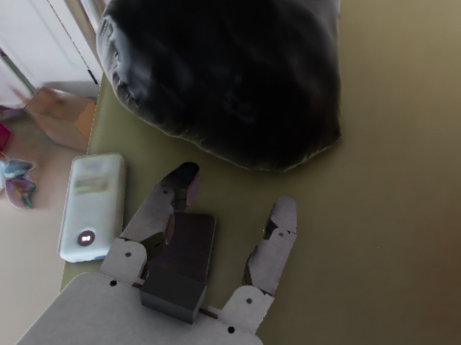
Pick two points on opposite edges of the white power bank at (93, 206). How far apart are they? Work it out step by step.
True span ≈ 7.1 cm
Endpoints: (65, 202), (122, 211)
Span in the image = √((122 - 65)² + (211 - 202)²) = 58 px
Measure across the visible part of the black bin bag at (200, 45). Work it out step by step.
True span ≈ 29.7 cm
Endpoints: (96, 45), (339, 45)
Span in the image = 339 - 96 = 243 px
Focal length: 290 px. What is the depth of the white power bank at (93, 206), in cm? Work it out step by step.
Distance from the camera = focal length × true span / span in the image = 290 × 7.1 / 58 = 35.5 cm
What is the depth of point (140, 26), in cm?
28.7
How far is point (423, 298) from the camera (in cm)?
33.9
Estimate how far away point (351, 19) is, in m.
0.556
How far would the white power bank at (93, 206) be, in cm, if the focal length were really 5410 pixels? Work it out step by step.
Distance from the camera = focal length × true span / span in the image = 5410 × 7.1 / 58 = 662.3 cm
